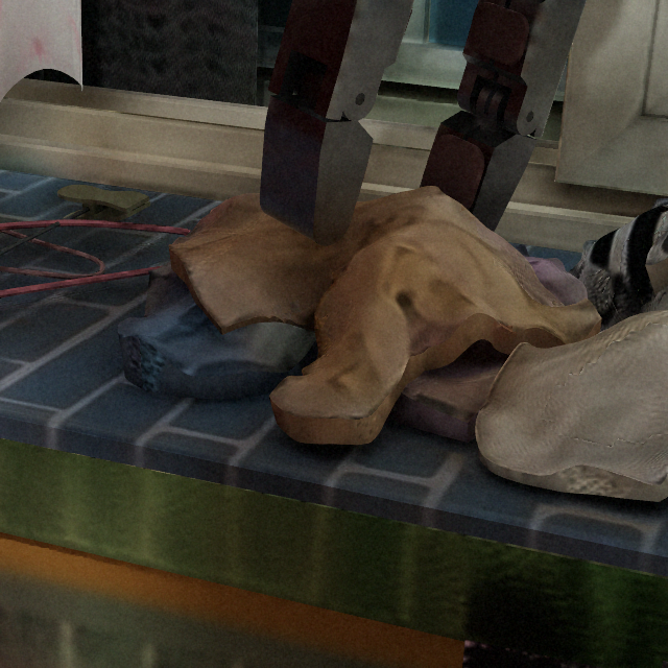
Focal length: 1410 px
How far does point column 139, row 330 lie from the point of view of this shot? (in centimetres)
57.6 centimeters
Can you tell how far point column 626, row 106 is from the camera? (in centimetres)
74.6 centimeters
From the camera, how far is the tan crumpled cloth at column 380, row 291? (in centimetres)
55.1 centimeters
